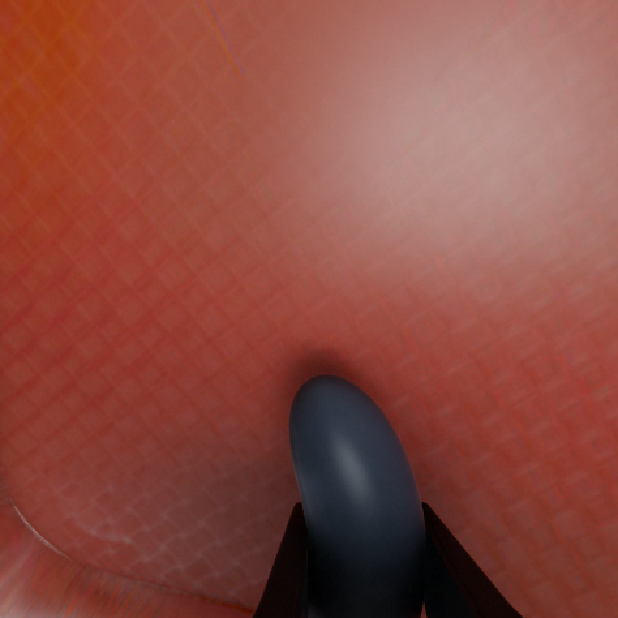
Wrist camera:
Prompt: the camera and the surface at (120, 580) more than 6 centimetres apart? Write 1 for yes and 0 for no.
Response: 1

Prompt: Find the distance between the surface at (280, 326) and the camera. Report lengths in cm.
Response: Looks like 9.9 centimetres.

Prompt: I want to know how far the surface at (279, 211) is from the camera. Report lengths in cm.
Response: About 8.7 centimetres.

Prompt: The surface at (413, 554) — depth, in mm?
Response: That's 81 millimetres.

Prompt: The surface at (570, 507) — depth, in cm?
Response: Approximately 10.8 centimetres.

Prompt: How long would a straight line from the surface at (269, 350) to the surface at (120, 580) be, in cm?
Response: Roughly 9.7 centimetres.

